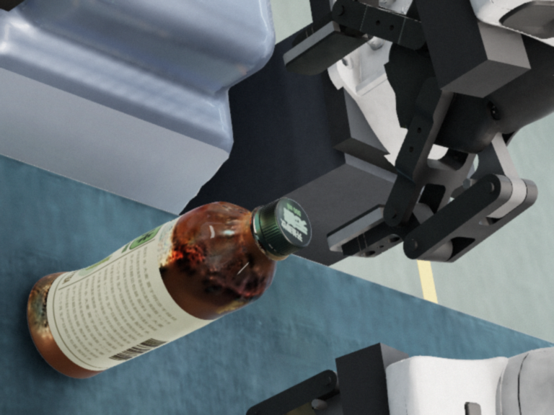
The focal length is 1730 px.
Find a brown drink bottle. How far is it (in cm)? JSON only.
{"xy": [96, 303], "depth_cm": 100.7}
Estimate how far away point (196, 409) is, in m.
1.137
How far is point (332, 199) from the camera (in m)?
1.445
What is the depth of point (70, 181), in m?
1.132
